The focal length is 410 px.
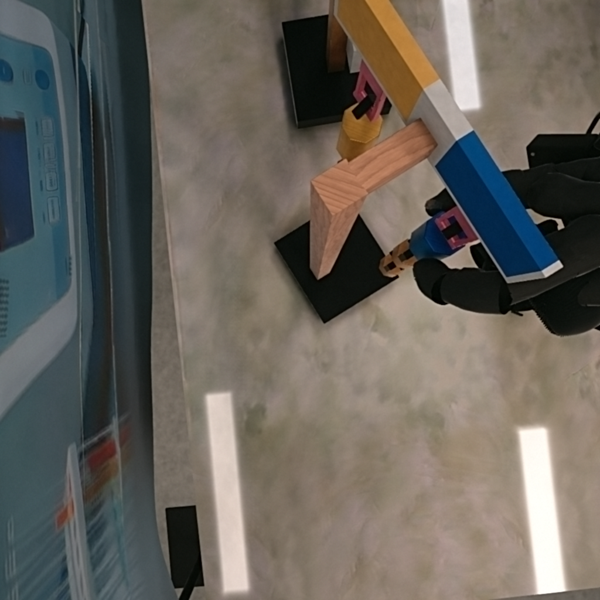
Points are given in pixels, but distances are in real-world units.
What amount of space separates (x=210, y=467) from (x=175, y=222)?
31.8cm

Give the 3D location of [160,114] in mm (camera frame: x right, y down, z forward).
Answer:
(-183, -244, 537)

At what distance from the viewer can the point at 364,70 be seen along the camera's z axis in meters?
0.20

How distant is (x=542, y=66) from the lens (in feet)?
1.73

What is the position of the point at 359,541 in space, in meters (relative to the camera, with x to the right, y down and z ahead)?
(0.075, 0.303, 0.513)

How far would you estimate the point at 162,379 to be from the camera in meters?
1.27

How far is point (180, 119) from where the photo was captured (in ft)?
1.76

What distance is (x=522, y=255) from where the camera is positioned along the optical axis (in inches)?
6.38

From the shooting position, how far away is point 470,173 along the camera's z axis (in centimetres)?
16.3

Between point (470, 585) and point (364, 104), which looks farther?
point (470, 585)

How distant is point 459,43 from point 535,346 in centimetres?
40.3

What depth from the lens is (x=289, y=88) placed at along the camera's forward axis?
534 mm

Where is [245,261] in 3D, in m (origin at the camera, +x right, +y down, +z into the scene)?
(-0.070, -0.050, 0.528)

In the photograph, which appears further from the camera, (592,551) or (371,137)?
(592,551)

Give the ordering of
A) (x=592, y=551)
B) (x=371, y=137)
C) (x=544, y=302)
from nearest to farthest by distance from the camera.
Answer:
(x=544, y=302) < (x=371, y=137) < (x=592, y=551)

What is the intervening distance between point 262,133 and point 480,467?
51.0 cm

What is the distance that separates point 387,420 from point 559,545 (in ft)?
0.86

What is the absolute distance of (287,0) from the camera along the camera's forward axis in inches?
21.18

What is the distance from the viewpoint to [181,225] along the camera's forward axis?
53.2 cm

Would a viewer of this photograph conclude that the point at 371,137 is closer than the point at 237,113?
Yes

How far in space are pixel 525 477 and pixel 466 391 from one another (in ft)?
0.42

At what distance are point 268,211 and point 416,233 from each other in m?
0.31

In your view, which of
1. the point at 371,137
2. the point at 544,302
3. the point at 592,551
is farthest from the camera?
the point at 592,551
